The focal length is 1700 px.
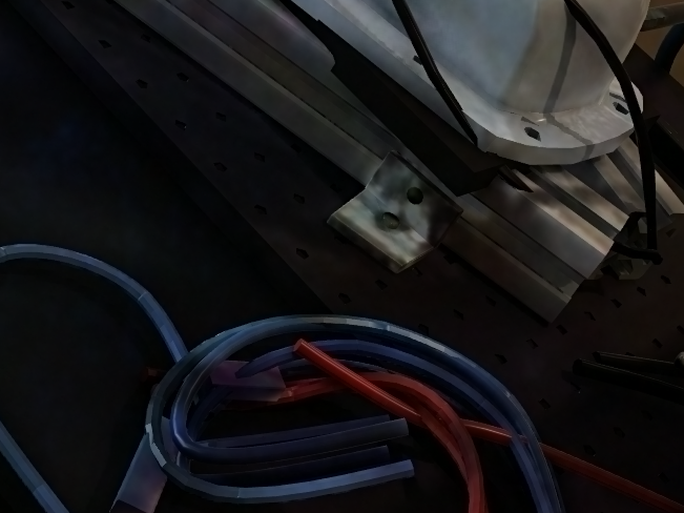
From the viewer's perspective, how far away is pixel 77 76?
0.70 metres

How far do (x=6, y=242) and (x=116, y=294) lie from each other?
1.70 inches

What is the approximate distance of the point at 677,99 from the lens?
39.54 inches

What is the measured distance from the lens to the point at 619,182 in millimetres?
752

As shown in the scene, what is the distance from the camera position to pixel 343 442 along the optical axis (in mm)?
536

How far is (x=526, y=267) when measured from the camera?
2.333ft

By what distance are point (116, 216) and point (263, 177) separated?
0.07 meters

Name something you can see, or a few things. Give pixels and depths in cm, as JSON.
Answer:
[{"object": "blue cable", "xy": [364, 347], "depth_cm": 61.7}]

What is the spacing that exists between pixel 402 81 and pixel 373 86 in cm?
1.3

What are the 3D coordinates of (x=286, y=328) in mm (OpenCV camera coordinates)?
(-20, 26, 609)

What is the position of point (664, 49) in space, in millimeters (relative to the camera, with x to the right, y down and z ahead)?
(193, -123, 1018)

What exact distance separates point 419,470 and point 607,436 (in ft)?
0.31

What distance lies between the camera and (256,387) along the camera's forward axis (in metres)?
0.59

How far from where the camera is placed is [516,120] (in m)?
0.71

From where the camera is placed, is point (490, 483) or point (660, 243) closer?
point (490, 483)

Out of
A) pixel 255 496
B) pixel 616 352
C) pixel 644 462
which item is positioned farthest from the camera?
pixel 616 352

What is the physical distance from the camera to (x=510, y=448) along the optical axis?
624 mm

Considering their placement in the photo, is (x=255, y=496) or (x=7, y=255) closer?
(x=255, y=496)
